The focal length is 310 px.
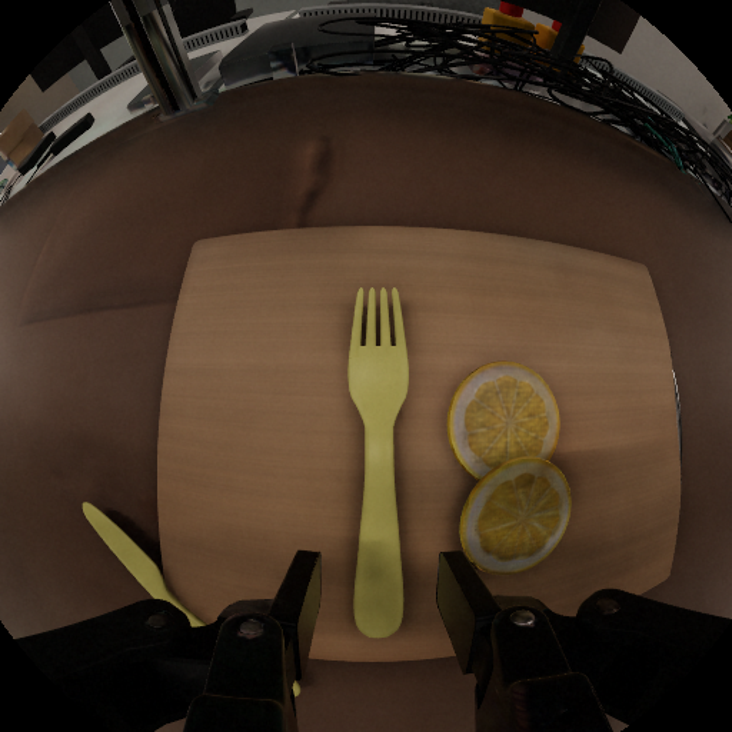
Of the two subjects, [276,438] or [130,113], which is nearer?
[276,438]

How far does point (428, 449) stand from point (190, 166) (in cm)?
29.4

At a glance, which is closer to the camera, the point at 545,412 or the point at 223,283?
the point at 545,412

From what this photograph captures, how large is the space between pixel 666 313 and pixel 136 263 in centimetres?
42.4

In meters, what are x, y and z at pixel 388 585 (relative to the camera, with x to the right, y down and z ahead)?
(0.010, 0.097, 0.112)

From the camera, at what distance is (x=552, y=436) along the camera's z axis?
0.423ft

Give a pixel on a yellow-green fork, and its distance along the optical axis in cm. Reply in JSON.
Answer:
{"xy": [381, 562], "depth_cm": 11.4}

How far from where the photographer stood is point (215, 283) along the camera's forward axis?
15.6 centimetres

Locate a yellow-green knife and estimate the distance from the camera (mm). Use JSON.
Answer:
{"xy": [133, 556], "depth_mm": 113}

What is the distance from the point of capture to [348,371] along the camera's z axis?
141 mm

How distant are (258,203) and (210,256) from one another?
57mm

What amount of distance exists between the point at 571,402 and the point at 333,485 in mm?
128

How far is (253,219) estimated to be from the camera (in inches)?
7.19

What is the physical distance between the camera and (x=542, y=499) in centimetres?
11.9

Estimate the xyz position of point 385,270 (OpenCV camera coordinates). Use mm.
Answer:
(10, -50, 155)

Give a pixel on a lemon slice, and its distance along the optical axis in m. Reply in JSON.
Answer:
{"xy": [503, 418], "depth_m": 0.132}

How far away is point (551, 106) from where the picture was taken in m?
0.226

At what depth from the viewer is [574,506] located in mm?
123

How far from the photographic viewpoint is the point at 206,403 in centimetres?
13.9

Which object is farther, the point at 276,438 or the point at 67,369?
the point at 67,369
